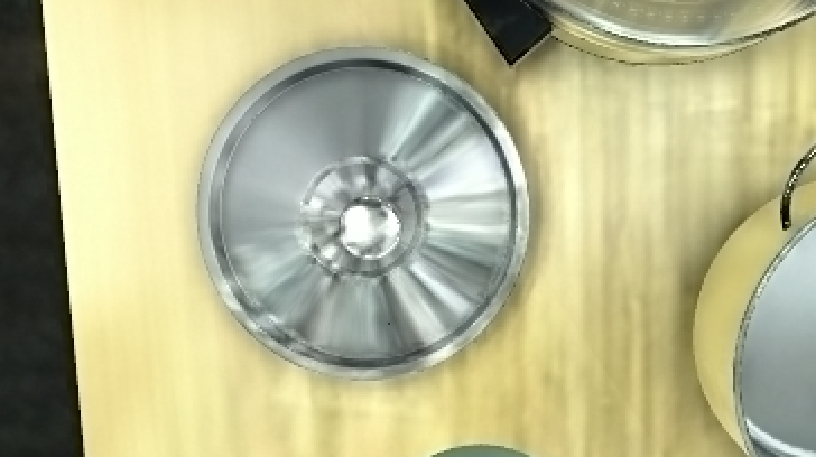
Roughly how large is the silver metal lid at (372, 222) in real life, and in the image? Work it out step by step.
Physical size ~ 11.8 cm
Opposite edges: (244, 94), (481, 331)
Size in the image = sqrt((481 - 244)**2 + (331 - 94)**2) = 335 px
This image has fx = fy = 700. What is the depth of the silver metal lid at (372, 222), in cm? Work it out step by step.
Distance from the camera = focal length * physical size / size in the image = 700 * 11.8 / 335 = 24.7 cm
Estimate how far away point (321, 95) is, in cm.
24.6
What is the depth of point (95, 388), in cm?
26.5
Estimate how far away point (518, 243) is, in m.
0.249
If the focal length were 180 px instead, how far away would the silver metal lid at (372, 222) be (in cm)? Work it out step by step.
Distance from the camera = focal length * physical size / size in the image = 180 * 11.8 / 335 = 6.3 cm
